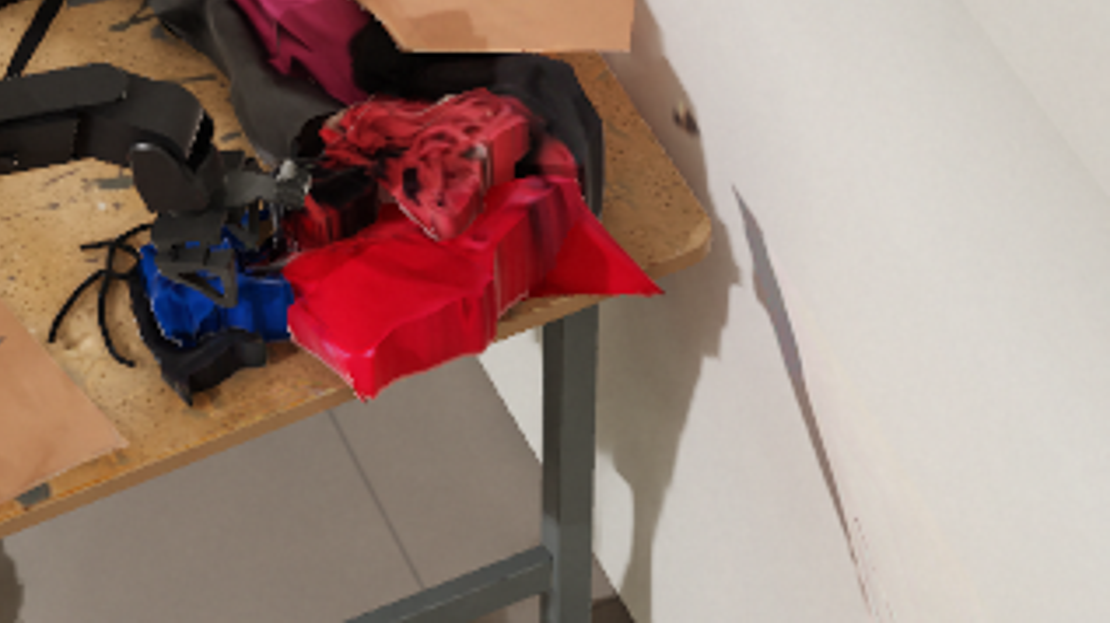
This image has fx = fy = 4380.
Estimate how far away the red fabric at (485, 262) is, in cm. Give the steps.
Actual size ~ 28.8 cm
Edges: (291, 333), (598, 221)
Size in the image = sqrt((598 - 291)**2 + (333 - 221)**2) = 327 px
Distance = focal length * actual size / size in the image = 4380 * 28.8 / 327 = 385.8 cm
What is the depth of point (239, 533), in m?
4.696
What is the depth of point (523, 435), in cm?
476.7
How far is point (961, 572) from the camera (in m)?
3.642
